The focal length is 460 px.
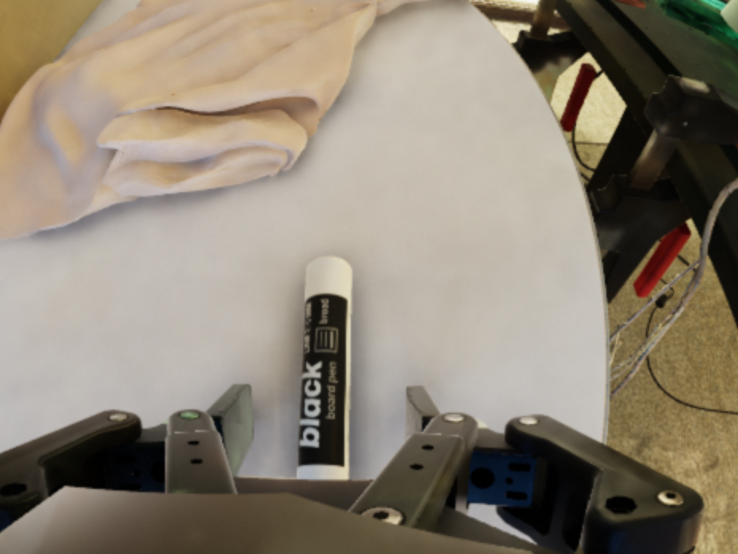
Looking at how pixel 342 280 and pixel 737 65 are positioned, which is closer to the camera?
pixel 342 280

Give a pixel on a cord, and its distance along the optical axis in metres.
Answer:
[729,188], 0.192 metres

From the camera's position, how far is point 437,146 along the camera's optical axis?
247 millimetres

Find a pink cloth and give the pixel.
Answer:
(140, 84)

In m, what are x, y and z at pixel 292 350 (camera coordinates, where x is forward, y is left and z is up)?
(0.179, 0.030, -0.029)

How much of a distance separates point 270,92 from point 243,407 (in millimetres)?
168

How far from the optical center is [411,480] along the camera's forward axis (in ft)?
0.23

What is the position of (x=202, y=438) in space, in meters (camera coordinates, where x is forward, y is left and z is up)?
(0.084, 0.033, -0.032)

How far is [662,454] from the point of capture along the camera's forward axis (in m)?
0.83

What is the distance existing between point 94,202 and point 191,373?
0.10 metres

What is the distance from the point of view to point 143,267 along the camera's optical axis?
0.20 m

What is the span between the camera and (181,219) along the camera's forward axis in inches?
8.43

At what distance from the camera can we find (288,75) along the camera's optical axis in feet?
0.78

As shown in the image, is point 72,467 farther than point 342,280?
No

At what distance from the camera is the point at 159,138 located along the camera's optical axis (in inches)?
7.81

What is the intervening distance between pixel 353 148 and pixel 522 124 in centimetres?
10.8

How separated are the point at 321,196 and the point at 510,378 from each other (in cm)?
12.3

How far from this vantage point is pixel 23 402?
15.8 cm

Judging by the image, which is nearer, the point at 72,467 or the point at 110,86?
the point at 72,467
